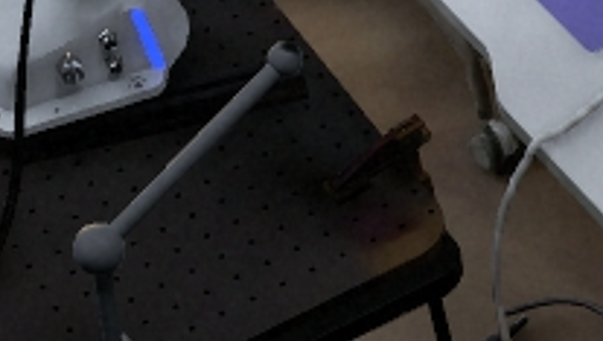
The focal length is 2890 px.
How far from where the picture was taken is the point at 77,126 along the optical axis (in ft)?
8.67

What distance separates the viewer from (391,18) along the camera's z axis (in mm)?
3853

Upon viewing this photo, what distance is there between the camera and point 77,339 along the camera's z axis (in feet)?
8.22

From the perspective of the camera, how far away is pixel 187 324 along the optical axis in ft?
8.20

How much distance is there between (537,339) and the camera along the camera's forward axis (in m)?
3.45

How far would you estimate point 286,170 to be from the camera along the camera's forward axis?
8.568ft

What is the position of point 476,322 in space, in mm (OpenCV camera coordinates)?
(211, 183, 3477)

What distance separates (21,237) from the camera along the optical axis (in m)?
2.60

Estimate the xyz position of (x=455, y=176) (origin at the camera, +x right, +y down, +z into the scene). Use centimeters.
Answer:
(19.5, 0.7, 364.4)

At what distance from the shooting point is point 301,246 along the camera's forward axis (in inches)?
100.20

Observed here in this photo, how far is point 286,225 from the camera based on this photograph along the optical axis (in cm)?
256.4

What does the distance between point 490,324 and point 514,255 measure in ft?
0.37

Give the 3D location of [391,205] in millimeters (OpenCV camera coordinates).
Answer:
(80, 31, 2564)
